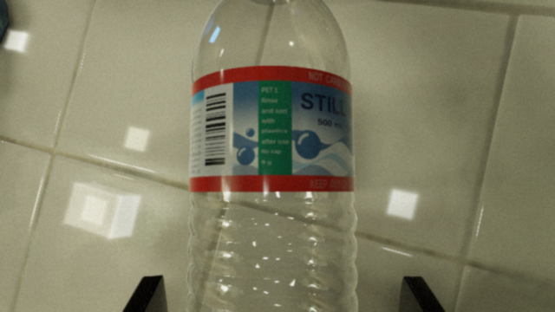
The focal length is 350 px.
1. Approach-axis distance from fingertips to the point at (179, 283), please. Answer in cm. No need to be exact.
Approx. 3 cm.
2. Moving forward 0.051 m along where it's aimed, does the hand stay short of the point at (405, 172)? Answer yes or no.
No.
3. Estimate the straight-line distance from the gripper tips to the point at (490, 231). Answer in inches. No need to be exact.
Approx. 3 in.
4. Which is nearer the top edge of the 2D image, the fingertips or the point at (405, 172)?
The point at (405, 172).
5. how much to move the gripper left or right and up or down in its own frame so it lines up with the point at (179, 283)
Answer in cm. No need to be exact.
Left 5 cm and down 3 cm.
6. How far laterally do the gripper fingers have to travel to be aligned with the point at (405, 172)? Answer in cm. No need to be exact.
Right 5 cm.
